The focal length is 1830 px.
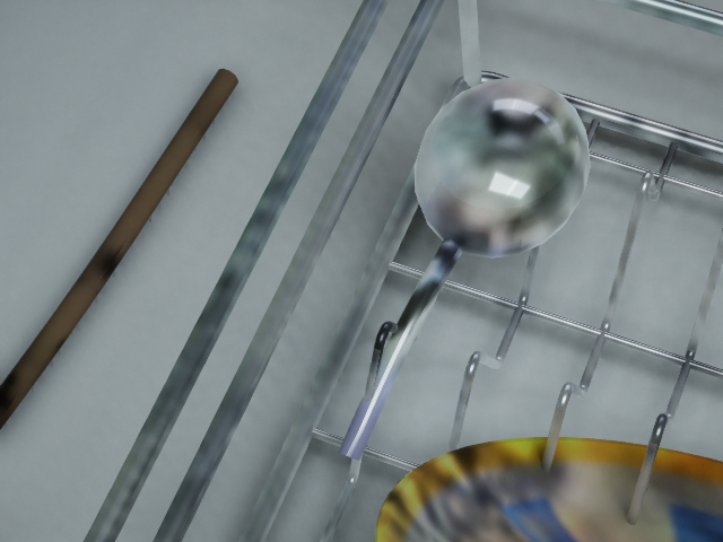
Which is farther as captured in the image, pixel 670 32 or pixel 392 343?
pixel 670 32

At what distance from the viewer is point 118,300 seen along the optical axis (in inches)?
27.46

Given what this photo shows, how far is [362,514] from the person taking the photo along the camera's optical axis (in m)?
0.647

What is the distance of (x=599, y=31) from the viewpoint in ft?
2.518

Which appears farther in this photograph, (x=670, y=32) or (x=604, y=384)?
(x=670, y=32)

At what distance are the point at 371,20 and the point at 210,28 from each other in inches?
7.11

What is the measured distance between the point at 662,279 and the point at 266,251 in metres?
0.153

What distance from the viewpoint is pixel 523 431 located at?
0.664 m

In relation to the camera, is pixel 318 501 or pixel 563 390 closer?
pixel 563 390

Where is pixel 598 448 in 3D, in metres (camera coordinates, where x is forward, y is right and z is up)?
(0.612, 0.079, -0.060)

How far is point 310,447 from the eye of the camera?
662 millimetres

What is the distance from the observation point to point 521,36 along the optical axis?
0.766 meters

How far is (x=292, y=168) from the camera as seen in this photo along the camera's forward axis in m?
0.572

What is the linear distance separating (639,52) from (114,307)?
244mm

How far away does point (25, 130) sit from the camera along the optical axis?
74.3 centimetres

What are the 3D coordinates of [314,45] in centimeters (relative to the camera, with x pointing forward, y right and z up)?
(76.6, -2.0, 9.5)

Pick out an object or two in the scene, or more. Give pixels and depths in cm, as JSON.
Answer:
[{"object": "thin brown stick", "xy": [218, 88], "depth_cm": 74.0}, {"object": "silver dish rack", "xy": [705, 148], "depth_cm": 69.7}, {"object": "ladle", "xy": [530, 184], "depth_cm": 61.2}]

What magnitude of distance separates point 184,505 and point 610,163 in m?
0.235
